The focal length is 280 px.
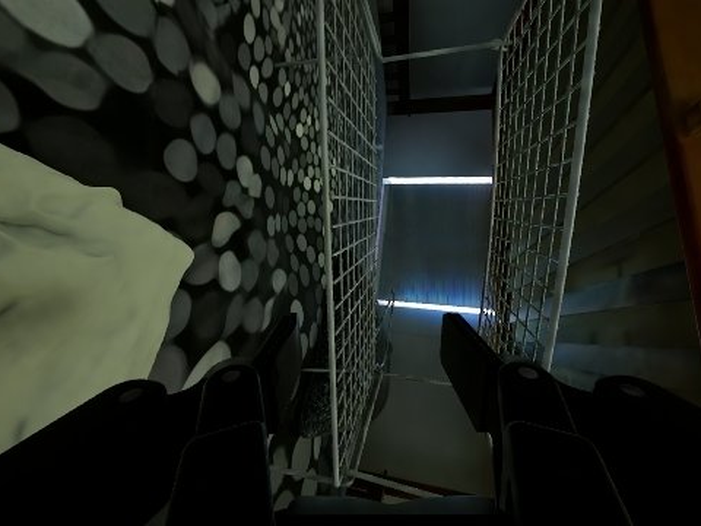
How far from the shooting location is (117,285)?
201 millimetres

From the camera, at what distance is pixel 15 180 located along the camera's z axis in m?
0.156

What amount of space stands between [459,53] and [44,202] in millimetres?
1899

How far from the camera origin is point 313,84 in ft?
2.010

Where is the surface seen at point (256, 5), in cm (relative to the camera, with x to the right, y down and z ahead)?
(-13.3, -37.0, 39.9)

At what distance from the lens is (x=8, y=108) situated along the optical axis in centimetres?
16.1

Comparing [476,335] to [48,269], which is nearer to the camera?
[476,335]

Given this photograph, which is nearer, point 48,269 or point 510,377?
point 510,377

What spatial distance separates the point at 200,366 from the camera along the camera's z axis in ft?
1.009

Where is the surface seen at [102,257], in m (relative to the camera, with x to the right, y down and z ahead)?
(-0.157, -0.004, 0.181)

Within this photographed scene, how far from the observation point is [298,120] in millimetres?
584

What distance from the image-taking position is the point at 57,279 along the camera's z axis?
160 mm

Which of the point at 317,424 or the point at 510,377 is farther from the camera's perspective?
the point at 317,424

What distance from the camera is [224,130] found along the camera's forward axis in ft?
1.124

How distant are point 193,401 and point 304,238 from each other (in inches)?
22.89

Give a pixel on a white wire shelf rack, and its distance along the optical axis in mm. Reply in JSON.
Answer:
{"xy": [322, 70], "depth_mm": 226}

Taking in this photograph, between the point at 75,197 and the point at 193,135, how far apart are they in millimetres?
146
